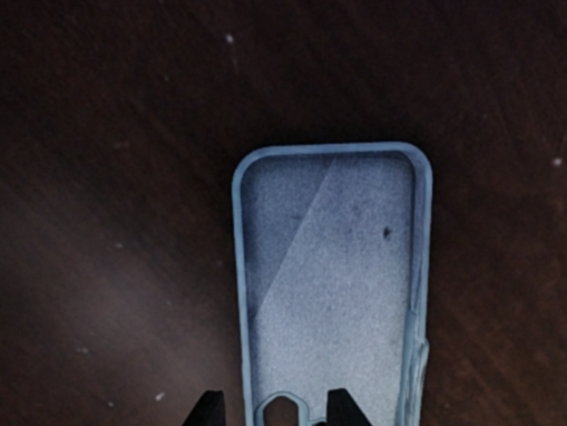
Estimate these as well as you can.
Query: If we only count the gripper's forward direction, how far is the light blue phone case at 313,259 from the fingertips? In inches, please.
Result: 1.9 inches
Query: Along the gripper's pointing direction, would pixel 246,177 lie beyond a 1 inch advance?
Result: yes
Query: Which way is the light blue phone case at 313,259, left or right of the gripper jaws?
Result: right
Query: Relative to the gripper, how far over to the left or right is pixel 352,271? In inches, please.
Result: right 1.3 inches
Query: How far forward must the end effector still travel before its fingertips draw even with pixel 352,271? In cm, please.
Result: 4.8 centimeters
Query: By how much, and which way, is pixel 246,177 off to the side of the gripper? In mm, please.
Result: left 11 millimeters
